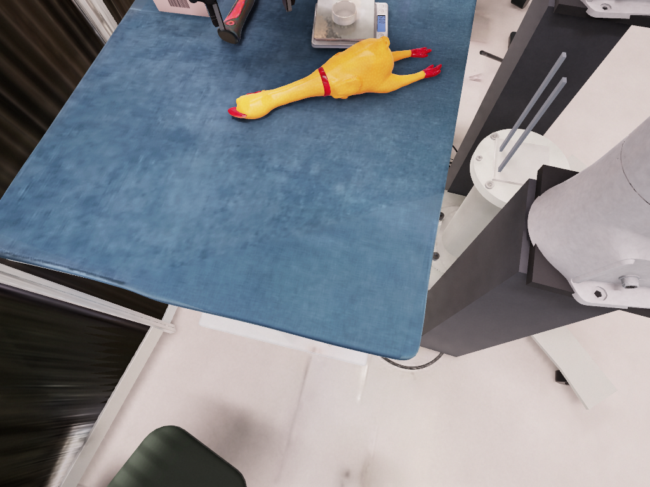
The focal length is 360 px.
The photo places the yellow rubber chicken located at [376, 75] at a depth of fifty-three centimetres.
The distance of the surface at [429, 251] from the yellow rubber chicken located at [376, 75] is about twenty-seven centimetres.
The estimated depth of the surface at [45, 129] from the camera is sixty-two centimetres.
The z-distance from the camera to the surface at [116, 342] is ninety-one centimetres.
